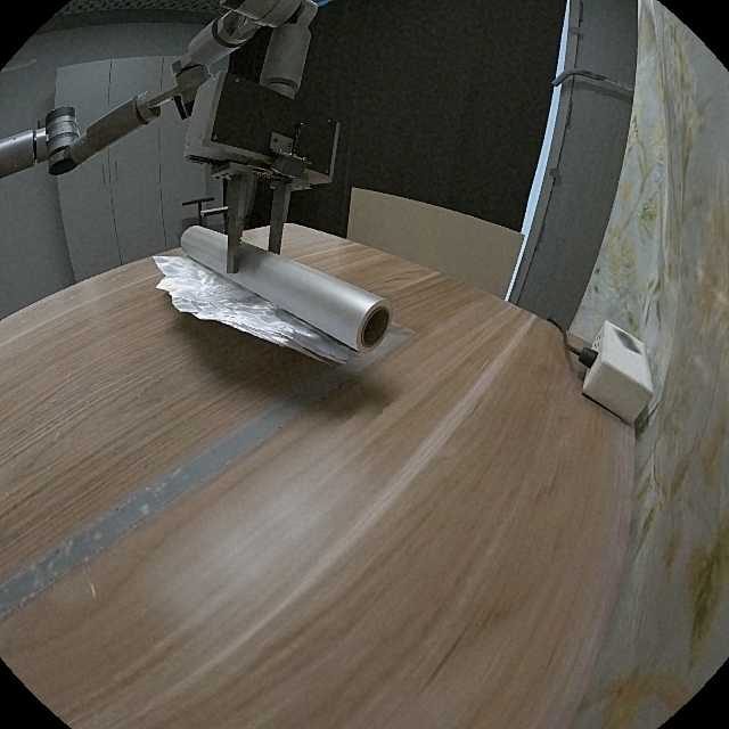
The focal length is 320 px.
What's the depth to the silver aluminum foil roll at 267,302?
The silver aluminum foil roll at 267,302 lies at roughly 27.7 cm from the camera.
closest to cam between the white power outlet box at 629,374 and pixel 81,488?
Checking the white power outlet box at 629,374 against pixel 81,488, the one with less depth is pixel 81,488.
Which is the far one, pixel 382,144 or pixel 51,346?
Of pixel 382,144 and pixel 51,346, the more remote from the camera is pixel 382,144.
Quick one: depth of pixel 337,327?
Along the camera's viewing axis, pixel 337,327 is 22.3 cm out.
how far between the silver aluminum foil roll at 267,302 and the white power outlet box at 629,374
A straight line from the silver aluminum foil roll at 267,302 to the white power outlet box at 629,374 would be 35.8 cm long.
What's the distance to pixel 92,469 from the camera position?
The camera sees pixel 92,469 at a depth of 15.6 cm.
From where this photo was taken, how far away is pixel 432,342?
The distance between the lens and pixel 432,342 is 32.8 cm.
